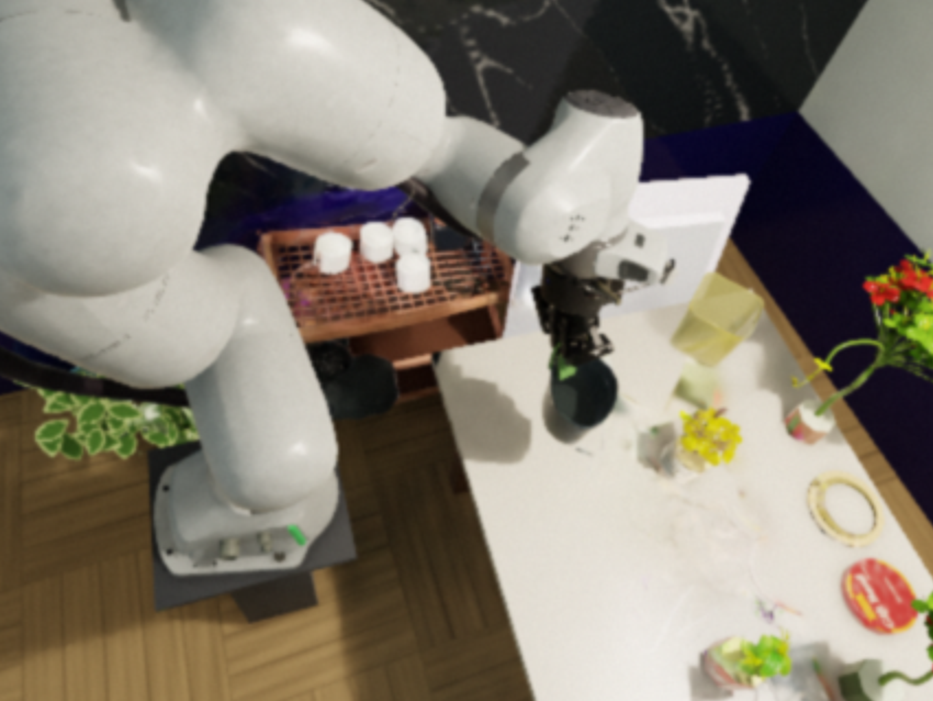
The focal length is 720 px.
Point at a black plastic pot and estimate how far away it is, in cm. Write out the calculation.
Position in the image: (591, 403)
Edge pixels: (542, 402), (614, 402)
Size in the image = 614 - 542 = 72 px
Physical size ≈ 8.5 cm
Distance from the camera = focal length * physical size / size in the image = 720 * 8.5 / 72 = 85.0 cm
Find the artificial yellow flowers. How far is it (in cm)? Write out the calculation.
Position in the image: (688, 464)
Edge pixels: (660, 463), (730, 422)
Size in the image = sqrt((730 - 660)^2 + (463 - 422)^2) = 81 px
Physical size ≈ 11.3 cm
Distance from the camera = focal length * physical size / size in the image = 720 * 11.3 / 81 = 100.4 cm
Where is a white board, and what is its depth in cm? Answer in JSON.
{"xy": [692, 192], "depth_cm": 111.7}
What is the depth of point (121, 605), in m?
1.191
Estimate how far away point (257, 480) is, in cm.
56.1
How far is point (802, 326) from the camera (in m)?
1.627
